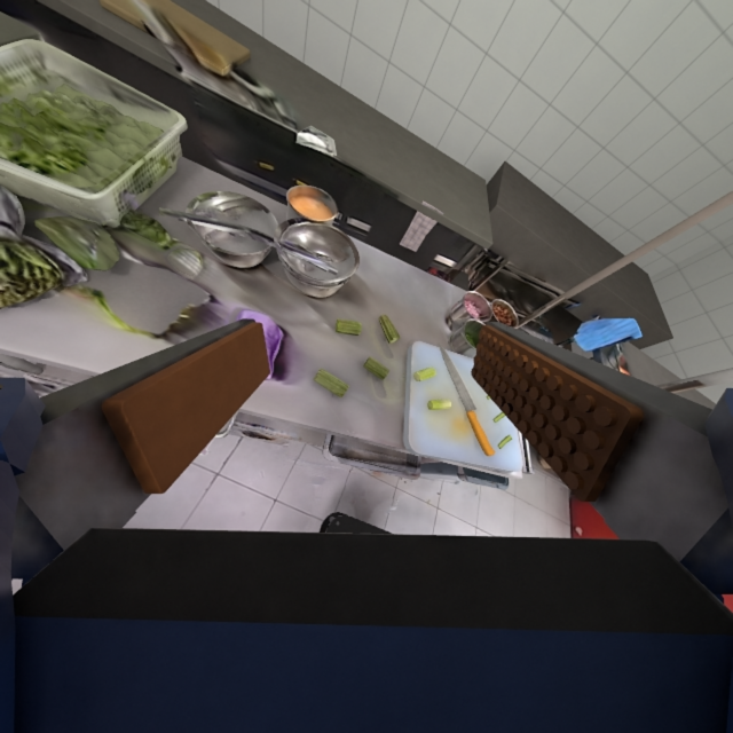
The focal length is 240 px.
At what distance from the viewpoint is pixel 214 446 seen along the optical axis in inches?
47.10

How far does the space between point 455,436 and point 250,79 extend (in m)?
1.79

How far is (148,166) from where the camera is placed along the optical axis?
1.946 feet

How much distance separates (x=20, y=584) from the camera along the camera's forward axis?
838mm

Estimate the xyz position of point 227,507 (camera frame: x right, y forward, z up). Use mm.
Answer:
(-646, 1122, -657)

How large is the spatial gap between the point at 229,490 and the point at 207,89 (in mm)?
1770

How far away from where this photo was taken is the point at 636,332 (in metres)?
1.15

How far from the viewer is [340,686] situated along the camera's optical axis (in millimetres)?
12

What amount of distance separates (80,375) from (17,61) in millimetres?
929

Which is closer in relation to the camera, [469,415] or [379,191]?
[469,415]

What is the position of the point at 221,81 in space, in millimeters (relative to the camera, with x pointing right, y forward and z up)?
(-625, 1042, 1228)

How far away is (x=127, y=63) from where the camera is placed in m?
1.01

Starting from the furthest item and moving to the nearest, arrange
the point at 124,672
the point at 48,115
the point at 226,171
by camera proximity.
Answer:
the point at 226,171
the point at 48,115
the point at 124,672

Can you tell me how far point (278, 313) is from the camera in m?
0.66

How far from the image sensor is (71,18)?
36.15 inches

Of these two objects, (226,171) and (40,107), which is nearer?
(40,107)

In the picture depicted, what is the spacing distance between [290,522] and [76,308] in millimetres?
1147
